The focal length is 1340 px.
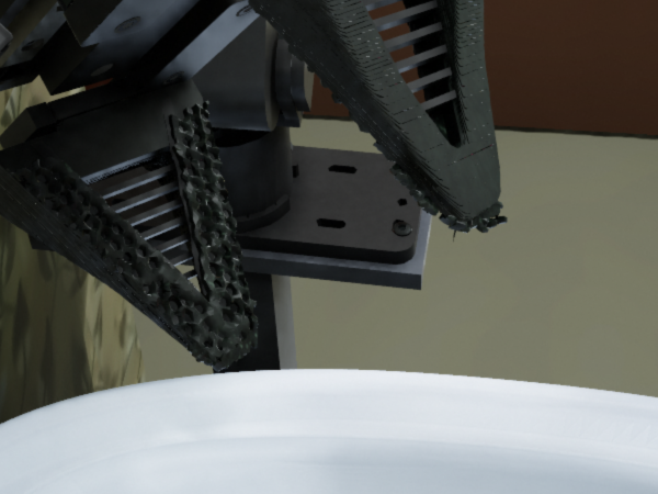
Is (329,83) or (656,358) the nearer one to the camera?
(329,83)

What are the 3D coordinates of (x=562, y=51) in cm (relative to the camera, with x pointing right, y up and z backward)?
(31.2, 26.2, -179.4)

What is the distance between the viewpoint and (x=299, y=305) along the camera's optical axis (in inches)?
67.04

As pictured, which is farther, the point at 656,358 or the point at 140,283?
the point at 656,358

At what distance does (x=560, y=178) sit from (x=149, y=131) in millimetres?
1533

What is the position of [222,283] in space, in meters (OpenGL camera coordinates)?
(-0.028, -0.010, -0.349)

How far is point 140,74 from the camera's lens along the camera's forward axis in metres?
0.354

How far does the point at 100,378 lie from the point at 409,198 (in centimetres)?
49.8

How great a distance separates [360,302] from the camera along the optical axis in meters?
1.704

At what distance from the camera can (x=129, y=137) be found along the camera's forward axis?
35.3 centimetres

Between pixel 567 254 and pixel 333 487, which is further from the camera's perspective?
pixel 567 254

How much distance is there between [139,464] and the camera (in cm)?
62.6

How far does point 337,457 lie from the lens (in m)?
0.629

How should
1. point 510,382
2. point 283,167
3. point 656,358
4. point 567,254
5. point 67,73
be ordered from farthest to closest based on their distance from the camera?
point 567,254 → point 656,358 → point 283,167 → point 510,382 → point 67,73

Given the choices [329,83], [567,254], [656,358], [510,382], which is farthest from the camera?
[567,254]

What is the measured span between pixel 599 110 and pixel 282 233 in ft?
4.105

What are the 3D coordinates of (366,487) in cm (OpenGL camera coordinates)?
(1.8, -11.4, -63.4)

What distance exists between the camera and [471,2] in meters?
0.280

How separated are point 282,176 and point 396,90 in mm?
427

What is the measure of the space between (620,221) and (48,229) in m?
1.522

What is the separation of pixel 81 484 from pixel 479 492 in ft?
0.610

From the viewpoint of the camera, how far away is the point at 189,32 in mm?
336

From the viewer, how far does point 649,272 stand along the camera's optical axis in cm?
172.4
